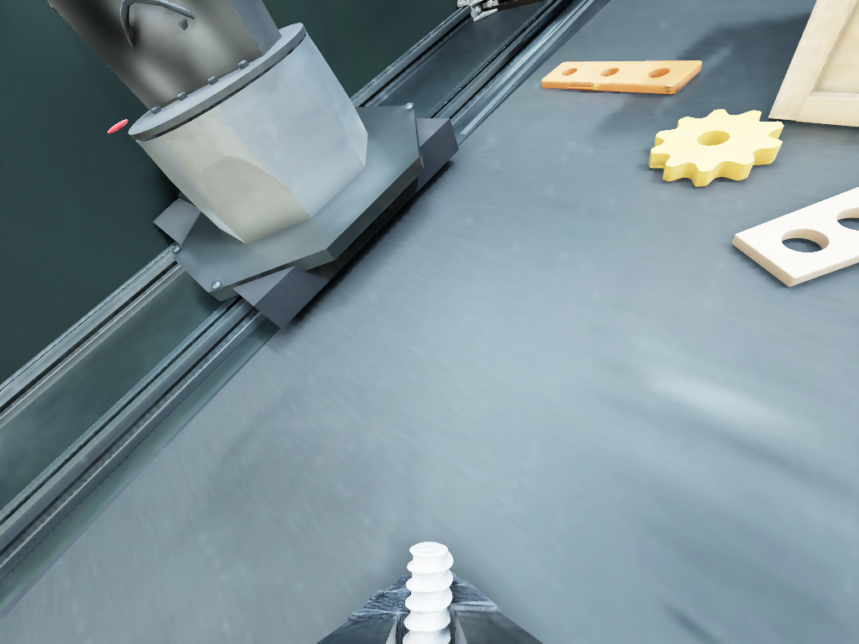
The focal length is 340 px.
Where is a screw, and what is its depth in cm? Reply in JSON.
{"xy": [431, 591], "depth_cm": 8.2}
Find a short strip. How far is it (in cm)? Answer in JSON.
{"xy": [792, 262], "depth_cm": 12.7}
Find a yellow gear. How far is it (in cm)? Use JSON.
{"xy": [736, 144], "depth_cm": 16.5}
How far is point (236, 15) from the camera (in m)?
0.17
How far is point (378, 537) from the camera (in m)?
0.13
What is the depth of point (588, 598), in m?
0.10
